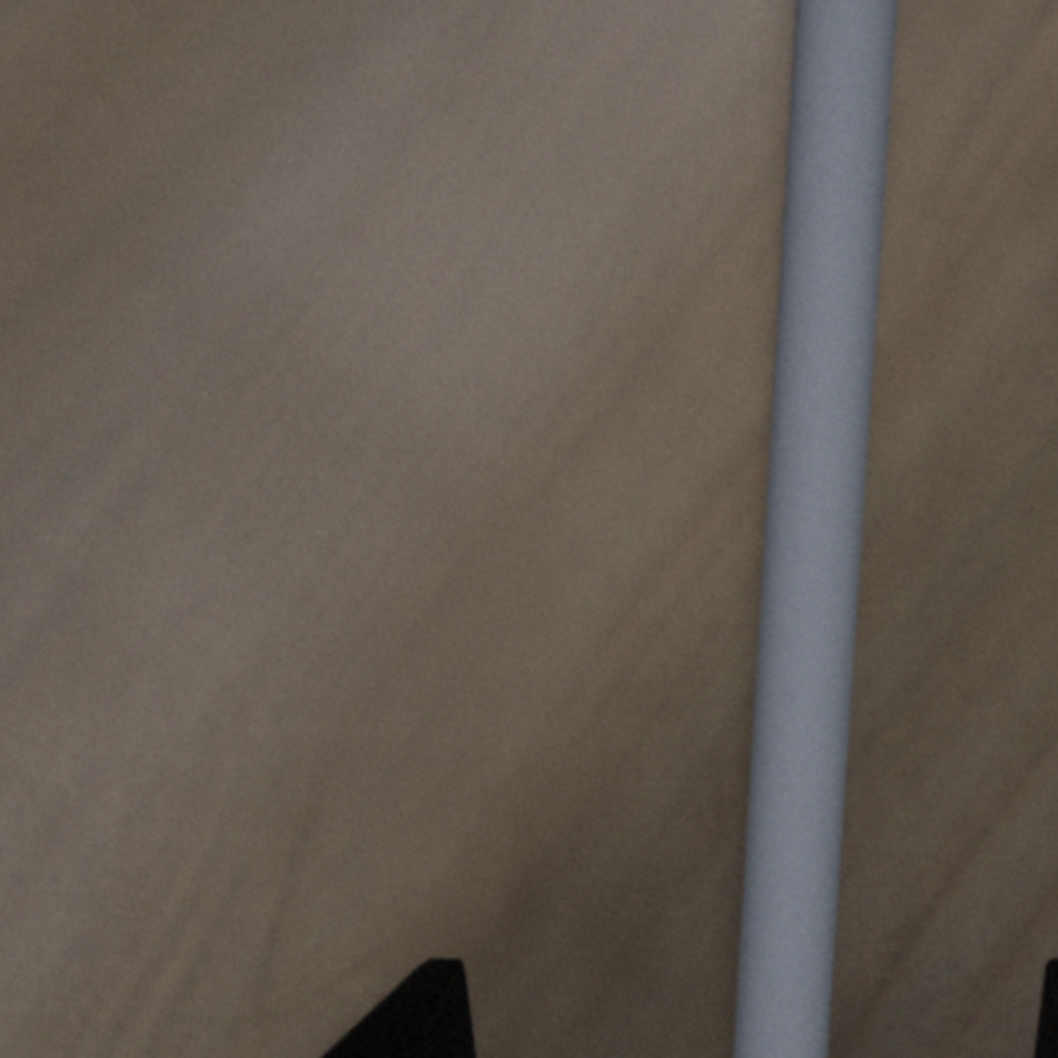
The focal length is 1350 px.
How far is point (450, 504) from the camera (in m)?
0.166
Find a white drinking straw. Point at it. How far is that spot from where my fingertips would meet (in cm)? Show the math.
Where the fingertips would meet: pixel (754, 1017), depth ≈ 11.0 cm
White drinking straw: pixel (858, 114), depth ≈ 15.4 cm
Ahead = object depth − fingertip depth = 15.4 − 11.0 = 4.4 cm
Right of the fingertips ≈ 1.3 cm
Down from the fingertips ≈ -8.9 cm
Distance = √(ahead² + right² + down²) = √(4.4² + 1.3² + (-8.9)²) = 10.0 cm
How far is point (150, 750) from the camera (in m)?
0.165
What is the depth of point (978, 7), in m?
0.166
